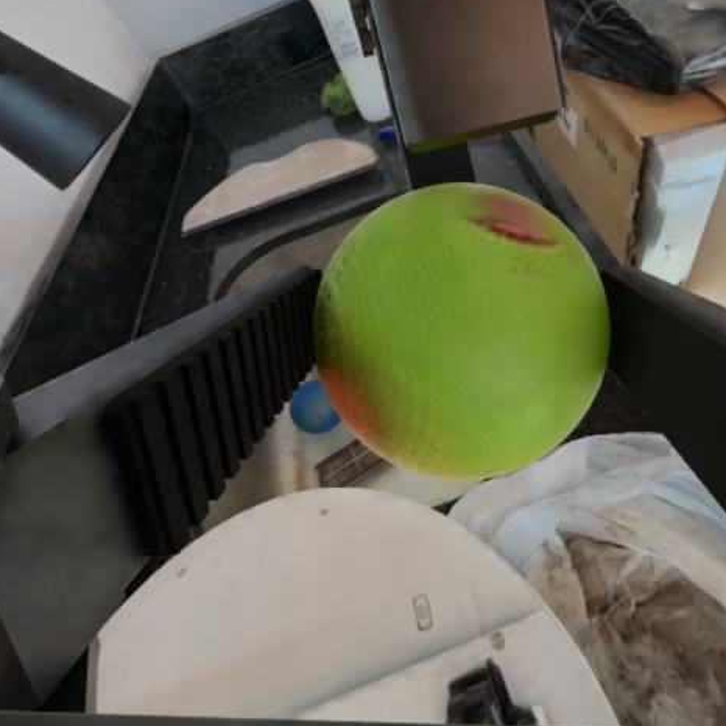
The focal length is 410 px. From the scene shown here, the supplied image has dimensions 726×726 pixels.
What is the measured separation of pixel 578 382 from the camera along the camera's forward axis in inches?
2.81

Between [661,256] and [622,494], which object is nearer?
[622,494]

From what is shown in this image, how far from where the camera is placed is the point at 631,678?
20.7 centimetres

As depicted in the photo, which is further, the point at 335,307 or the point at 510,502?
the point at 510,502

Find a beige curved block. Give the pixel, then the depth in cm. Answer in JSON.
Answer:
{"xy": [324, 156], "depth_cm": 57.3}

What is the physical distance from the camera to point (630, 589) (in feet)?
0.795

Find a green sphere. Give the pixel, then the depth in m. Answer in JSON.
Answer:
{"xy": [413, 343], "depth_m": 0.069}

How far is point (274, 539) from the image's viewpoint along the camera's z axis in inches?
11.85

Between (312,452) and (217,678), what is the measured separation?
1.008ft

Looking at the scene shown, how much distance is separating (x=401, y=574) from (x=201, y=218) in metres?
0.541

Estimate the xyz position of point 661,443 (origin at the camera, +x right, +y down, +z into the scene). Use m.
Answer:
(0.190, 0.049, 0.238)

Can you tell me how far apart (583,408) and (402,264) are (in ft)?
0.151

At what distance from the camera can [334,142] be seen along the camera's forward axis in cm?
58.2

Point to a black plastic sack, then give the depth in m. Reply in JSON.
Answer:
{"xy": [591, 36], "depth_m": 0.493}

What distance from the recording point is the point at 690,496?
215 mm

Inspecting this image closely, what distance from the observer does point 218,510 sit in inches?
17.97

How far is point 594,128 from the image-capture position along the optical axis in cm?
57.1

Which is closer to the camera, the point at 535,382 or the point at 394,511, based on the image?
the point at 535,382

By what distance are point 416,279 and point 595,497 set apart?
0.739ft

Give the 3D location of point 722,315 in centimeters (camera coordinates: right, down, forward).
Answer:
(5.5, -0.7, 5.3)
